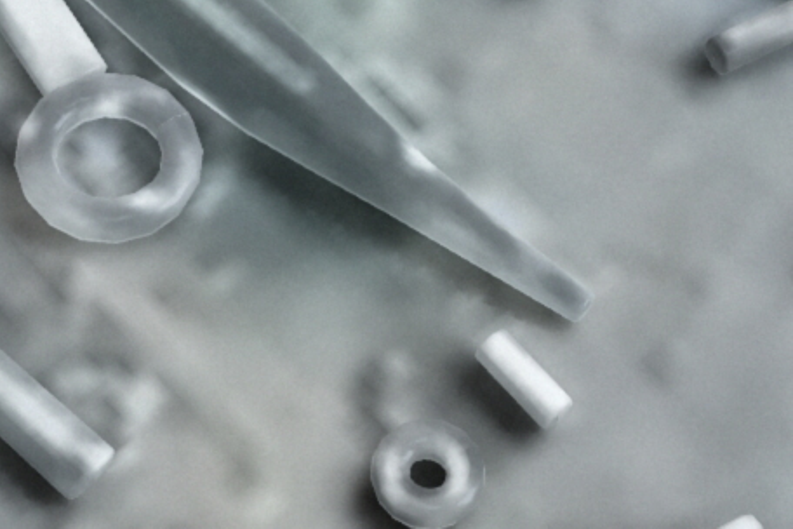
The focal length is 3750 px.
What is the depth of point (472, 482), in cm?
48.0
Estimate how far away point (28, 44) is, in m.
0.507
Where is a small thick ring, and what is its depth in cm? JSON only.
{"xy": [397, 489], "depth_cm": 47.9}
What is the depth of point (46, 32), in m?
0.508
